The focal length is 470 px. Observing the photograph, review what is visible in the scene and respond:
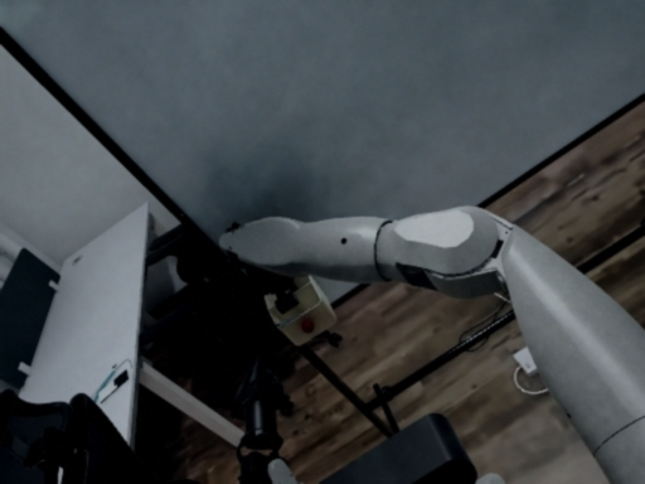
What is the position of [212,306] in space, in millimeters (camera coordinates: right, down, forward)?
(-501, 295, 2123)

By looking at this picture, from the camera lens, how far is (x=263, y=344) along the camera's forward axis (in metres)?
2.25

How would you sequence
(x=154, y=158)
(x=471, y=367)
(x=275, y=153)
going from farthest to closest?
1. (x=471, y=367)
2. (x=275, y=153)
3. (x=154, y=158)

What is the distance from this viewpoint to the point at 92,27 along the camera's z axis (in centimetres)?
73.6

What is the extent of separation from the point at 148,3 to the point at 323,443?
5.574ft

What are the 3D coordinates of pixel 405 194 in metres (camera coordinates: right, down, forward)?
(0.188, -0.108, 1.066)

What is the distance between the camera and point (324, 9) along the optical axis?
815 mm

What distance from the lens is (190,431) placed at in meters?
2.35

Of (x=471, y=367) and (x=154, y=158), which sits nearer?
(x=154, y=158)

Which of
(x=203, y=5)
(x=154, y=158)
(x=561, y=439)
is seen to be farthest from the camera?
(x=561, y=439)

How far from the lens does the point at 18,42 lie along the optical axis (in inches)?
28.33

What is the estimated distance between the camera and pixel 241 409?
0.84m

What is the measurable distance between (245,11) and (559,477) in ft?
4.97

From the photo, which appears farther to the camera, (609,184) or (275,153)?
(609,184)

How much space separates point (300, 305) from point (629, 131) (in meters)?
1.94

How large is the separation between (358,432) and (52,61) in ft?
5.35

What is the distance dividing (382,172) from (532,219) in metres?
1.37

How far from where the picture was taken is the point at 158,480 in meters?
1.41

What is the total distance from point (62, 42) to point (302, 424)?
1728mm

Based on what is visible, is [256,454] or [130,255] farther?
[130,255]

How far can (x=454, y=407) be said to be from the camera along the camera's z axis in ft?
5.65

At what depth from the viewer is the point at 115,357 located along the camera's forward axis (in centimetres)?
173.6

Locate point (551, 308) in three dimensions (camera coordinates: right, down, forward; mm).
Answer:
(241, 70, 492)
